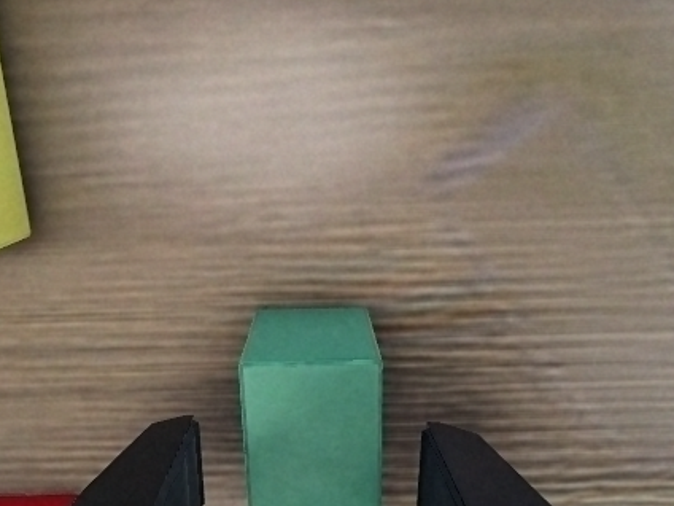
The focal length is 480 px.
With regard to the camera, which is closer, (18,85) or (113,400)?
(18,85)

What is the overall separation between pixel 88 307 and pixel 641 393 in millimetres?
148

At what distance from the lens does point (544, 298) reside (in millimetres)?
124

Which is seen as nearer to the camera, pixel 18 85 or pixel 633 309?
pixel 18 85

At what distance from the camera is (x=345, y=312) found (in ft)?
0.39

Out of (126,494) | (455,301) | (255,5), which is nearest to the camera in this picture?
(126,494)

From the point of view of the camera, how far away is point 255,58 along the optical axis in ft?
0.35

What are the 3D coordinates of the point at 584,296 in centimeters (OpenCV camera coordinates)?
(6.2, 1.1, 12.5)

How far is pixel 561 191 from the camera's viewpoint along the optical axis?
11.7 cm

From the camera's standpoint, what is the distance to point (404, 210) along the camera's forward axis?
0.12 m

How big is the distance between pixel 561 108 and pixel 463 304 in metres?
0.05

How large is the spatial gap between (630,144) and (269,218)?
86mm

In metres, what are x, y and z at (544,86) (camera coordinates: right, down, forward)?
(0.047, -0.038, 0.110)

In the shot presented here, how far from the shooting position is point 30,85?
0.10 meters

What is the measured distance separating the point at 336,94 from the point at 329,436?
2.93 inches

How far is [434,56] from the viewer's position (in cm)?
10.8

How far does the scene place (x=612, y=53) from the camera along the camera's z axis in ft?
0.36
